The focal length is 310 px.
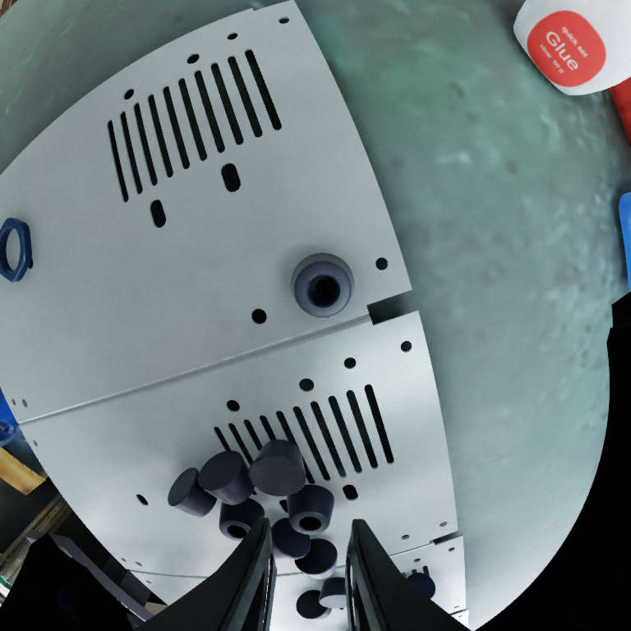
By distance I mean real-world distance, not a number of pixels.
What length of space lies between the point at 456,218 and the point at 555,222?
45mm

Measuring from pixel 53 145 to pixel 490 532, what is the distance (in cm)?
27.7

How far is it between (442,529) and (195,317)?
0.448 feet

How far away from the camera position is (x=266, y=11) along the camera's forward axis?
69mm

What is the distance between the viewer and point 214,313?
9.1 centimetres

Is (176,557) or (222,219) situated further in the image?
(176,557)

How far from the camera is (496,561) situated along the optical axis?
0.429 feet

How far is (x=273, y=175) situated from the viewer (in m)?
0.082

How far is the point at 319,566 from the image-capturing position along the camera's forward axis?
97 mm

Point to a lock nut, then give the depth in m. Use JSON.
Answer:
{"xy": [16, 224], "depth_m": 0.080}

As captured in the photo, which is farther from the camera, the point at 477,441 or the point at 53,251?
the point at 477,441

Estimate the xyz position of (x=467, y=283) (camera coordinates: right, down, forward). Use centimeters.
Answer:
(5.1, -1.1, 9.7)

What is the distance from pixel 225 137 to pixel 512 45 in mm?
123

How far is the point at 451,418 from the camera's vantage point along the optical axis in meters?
0.107

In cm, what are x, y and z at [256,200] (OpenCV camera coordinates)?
(-1.7, -3.3, 8.4)

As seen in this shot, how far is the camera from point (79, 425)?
103 millimetres

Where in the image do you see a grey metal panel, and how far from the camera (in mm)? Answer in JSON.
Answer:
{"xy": [114, 297], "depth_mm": 91}

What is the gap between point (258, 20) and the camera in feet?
0.230
